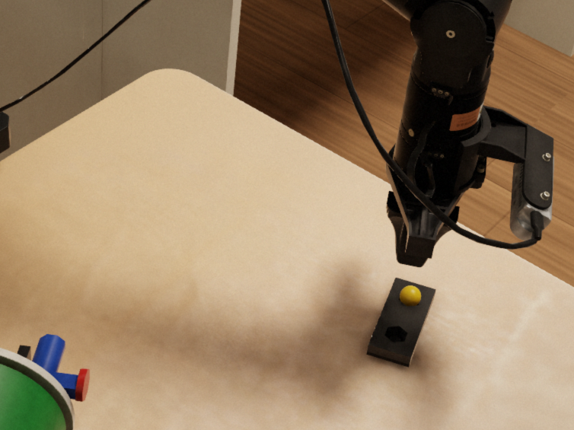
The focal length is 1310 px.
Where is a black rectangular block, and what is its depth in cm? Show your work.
Position in the image: (400, 341)
Opposite edges: (380, 314), (422, 329)
Size in pixels = √((422 - 380)² + (329 - 314)²) = 45 px
True size ≈ 3.7 cm
Depth = focal length · true size / size in pixels = 1310 · 3.7 / 45 = 107.7 cm
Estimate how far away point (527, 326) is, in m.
1.119
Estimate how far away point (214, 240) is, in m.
1.134
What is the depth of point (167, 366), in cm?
102.1
